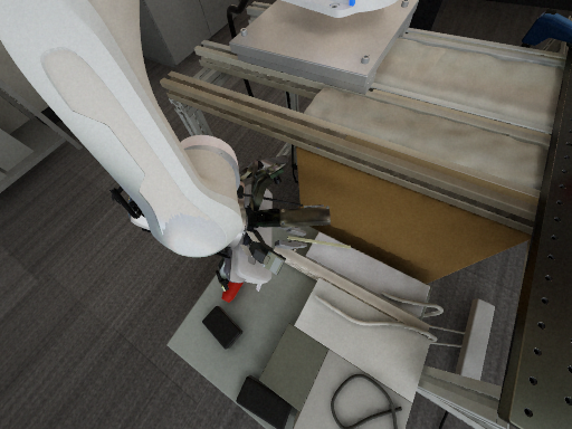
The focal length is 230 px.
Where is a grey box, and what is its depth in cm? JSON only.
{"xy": [292, 359], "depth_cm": 47.1}
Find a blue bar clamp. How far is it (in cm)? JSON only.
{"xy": [561, 24], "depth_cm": 38.2}
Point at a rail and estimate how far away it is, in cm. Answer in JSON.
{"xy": [397, 313], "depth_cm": 49.0}
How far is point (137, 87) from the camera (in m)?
0.164
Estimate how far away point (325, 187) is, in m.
0.495
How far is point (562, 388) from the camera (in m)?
0.196
